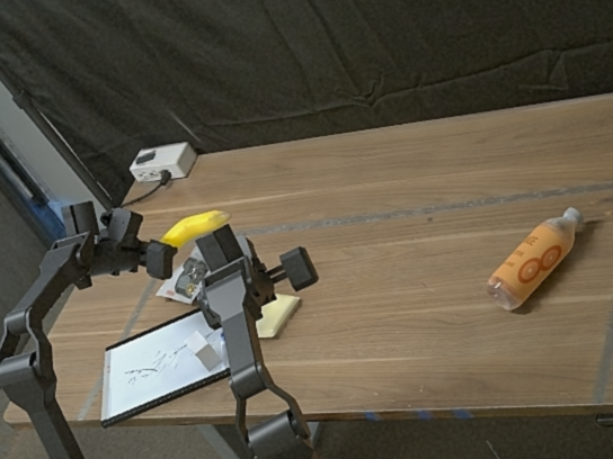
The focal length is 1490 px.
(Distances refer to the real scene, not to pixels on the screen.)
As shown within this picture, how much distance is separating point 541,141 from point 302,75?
0.54m

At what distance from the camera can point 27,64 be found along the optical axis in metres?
3.24

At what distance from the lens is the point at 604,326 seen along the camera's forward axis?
2.38m

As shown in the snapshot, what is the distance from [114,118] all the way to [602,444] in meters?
1.31

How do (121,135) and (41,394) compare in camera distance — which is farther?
(121,135)

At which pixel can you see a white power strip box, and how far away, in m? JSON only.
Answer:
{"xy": [151, 168], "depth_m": 3.288}

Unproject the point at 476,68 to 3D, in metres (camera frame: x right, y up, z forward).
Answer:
(0.329, 0.314, 2.881)

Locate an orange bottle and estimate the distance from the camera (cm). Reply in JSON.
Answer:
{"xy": [556, 248], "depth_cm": 249.2}

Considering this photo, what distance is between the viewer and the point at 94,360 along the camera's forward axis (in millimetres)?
2956

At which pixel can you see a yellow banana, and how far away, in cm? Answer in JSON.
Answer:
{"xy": [204, 223], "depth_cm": 273.0}

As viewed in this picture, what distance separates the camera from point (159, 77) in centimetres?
314.9

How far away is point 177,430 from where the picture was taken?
406.6 centimetres

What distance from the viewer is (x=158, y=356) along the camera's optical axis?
2.85 meters

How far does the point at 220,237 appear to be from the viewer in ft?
7.19

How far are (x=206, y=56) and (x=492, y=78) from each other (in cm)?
59.5

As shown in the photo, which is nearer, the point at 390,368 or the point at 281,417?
the point at 281,417

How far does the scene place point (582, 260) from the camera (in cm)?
251.1

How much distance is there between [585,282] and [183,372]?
0.78 meters

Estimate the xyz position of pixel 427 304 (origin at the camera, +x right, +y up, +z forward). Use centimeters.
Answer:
(21.3, -13.2, 261.5)

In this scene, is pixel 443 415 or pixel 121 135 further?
pixel 121 135
